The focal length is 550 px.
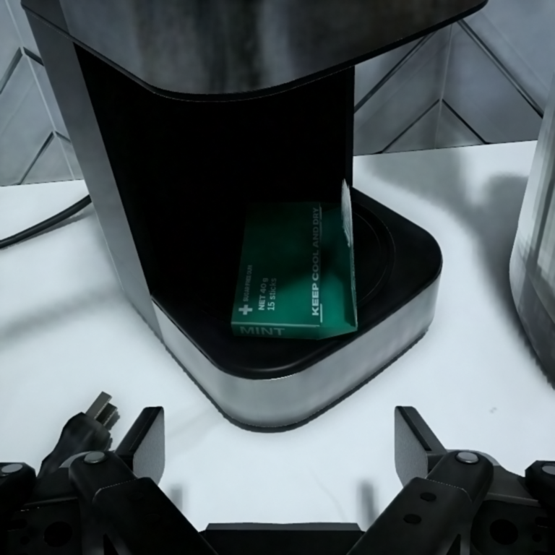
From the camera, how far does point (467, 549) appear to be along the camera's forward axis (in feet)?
0.358

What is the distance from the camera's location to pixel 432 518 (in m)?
0.097

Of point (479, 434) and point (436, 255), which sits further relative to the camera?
point (436, 255)

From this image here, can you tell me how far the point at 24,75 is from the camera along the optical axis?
392mm

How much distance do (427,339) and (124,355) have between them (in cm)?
16.9

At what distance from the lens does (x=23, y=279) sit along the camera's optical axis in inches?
14.32

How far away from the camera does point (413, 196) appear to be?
40.1 centimetres

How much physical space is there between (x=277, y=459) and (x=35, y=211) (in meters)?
0.285

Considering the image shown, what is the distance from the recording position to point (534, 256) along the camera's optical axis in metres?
0.275

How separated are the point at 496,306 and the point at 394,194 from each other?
12.5cm

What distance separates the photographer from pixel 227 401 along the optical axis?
0.838 ft

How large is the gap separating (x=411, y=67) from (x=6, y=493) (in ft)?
1.251

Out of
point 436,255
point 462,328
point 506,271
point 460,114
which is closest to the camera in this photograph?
point 436,255

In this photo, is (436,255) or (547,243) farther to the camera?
(436,255)

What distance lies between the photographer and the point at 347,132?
307 mm

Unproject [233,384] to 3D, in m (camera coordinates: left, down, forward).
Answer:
(0.020, 0.048, 0.243)

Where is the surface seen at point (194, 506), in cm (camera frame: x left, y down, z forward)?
(3.7, 10.1, 24.2)
